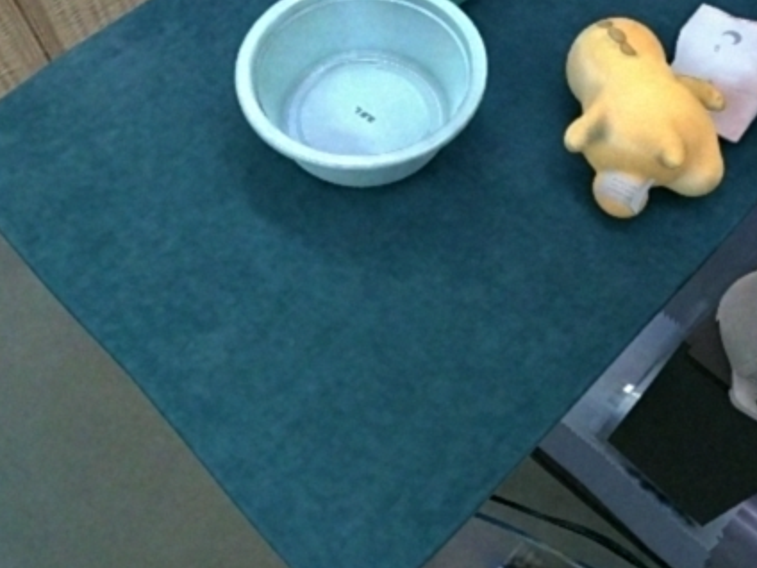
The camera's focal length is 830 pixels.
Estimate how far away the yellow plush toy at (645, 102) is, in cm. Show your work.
Physical span: about 18.4 cm
Opposite edges: (643, 206), (647, 28)
Span in the image = sqrt((647 - 643)^2 + (206 - 28)^2) = 178 px
Distance = focal length * physical span / span in the image = 830 * 18.4 / 178 = 85.8 cm
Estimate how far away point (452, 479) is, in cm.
71.8
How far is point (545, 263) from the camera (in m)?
0.817
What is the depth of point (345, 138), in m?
0.912
